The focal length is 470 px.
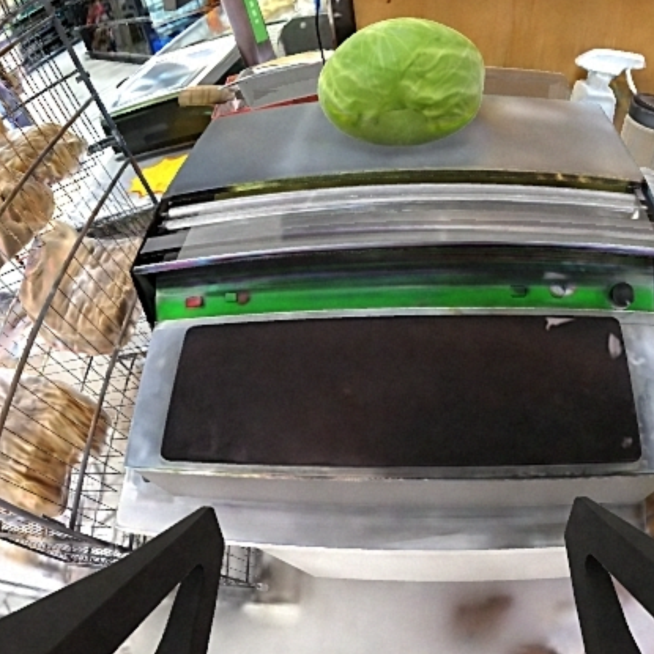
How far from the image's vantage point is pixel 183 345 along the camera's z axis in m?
0.425

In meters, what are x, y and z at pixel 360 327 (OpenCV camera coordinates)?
(0.028, 0.000, 0.390)

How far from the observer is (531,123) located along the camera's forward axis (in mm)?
438

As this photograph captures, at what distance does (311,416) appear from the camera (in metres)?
0.358

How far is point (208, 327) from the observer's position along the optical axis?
0.428 metres

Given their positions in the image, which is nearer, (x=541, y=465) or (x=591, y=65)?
(x=541, y=465)

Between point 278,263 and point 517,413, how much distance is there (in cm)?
24.6

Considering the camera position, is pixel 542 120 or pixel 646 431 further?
pixel 542 120

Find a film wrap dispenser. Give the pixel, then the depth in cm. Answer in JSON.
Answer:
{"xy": [486, 301], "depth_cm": 38.0}

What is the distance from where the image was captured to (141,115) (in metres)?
0.924

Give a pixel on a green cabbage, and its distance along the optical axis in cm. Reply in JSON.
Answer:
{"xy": [367, 92], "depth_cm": 37.2}

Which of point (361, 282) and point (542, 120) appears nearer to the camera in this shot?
point (361, 282)

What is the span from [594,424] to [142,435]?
38.2 centimetres

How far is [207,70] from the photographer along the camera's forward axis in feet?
3.057

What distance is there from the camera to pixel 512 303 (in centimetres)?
37.5

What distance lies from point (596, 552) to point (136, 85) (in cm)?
126.8

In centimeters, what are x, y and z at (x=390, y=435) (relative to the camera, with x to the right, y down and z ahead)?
(4.6, 8.0, 33.5)

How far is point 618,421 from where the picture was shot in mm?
296

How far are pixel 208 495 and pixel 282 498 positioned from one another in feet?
0.271
